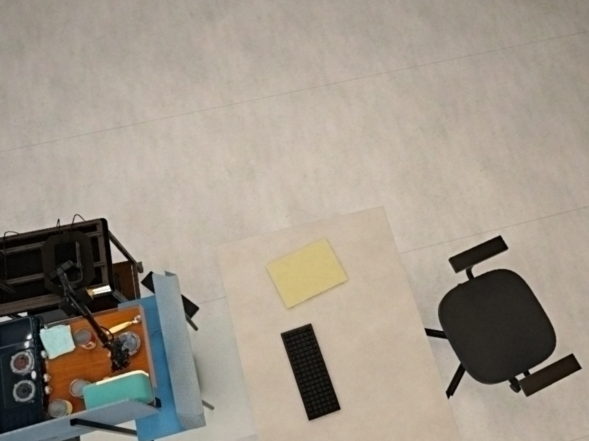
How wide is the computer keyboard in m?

0.13

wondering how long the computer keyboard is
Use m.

0.36

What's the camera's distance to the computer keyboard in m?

2.21

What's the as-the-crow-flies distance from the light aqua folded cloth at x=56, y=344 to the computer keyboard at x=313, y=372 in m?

1.03

